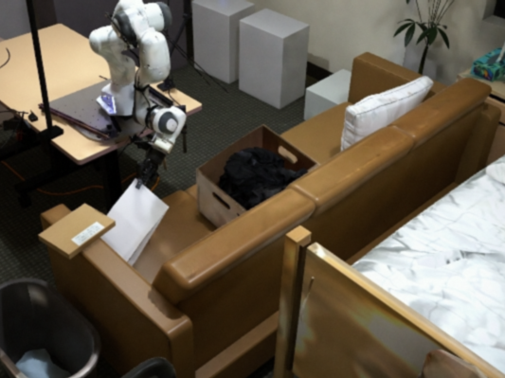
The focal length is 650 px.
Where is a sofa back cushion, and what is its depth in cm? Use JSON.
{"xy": [319, 185], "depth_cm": 236.3}
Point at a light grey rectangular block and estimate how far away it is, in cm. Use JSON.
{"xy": [270, 49], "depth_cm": 417.2}
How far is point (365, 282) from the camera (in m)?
1.794
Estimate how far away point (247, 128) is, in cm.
420.2
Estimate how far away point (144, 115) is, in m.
2.561
